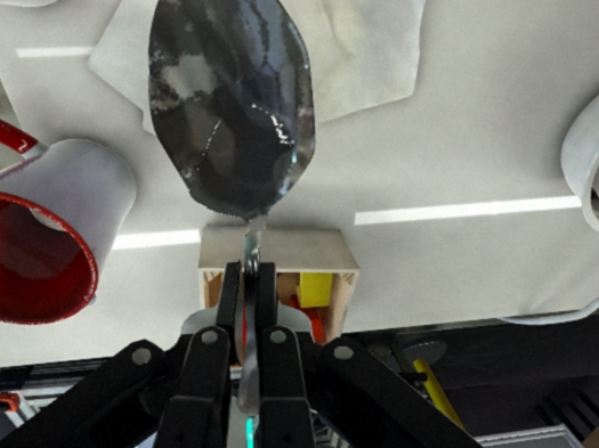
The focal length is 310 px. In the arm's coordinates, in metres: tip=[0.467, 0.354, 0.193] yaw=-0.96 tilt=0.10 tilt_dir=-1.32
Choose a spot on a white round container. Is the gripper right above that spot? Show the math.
White round container: at (577, 147)
Where the gripper would land: (244, 164)
Error right in the picture ≈ 0.275 m
Error up in the picture ≈ 0.014 m
Picture right, in the arm's axes = (cos(yaw), sin(yaw)) = (cos(-0.96), sin(-0.96)) = (0.574, -0.819)
Picture up, in the arm's axes = (-sin(yaw), cos(yaw)) = (0.819, 0.574)
Move = error right × picture right + error up × picture up = 0.275 × (0.574, -0.819) + 0.014 × (0.819, 0.574) = (0.169, -0.217) m
New position = tip + move = (0.467, 0.354) + (0.169, -0.217) = (0.636, 0.137) m
Length of the move = √(0.169² + (-0.217)²) = 0.275 m
Lined up (within 0.02 m)? 0.275 ≥ 0.02, so no
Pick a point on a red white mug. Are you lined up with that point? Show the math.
Red white mug: at (26, 274)
Where the gripper would land: (244, 164)
Error right in the picture ≈ -0.149 m
Error up in the picture ≈ -0.043 m
Picture right, in the arm's axes = (cos(yaw), sin(yaw)) = (cos(-0.96), sin(-0.96)) = (0.574, -0.819)
Picture up, in the arm's axes = (-sin(yaw), cos(yaw)) = (0.819, 0.574)
Move = error right × picture right + error up × picture up = -0.149 × (0.574, -0.819) + (-0.043) × (0.819, 0.574) = (-0.121, 0.097) m
New position = tip + move = (0.467, 0.354) + (-0.121, 0.097) = (0.346, 0.451) m
Length of the move = √((-0.121)² + 0.097²) = 0.155 m
Lined up (within 0.02 m)? 0.155 ≥ 0.02, so no
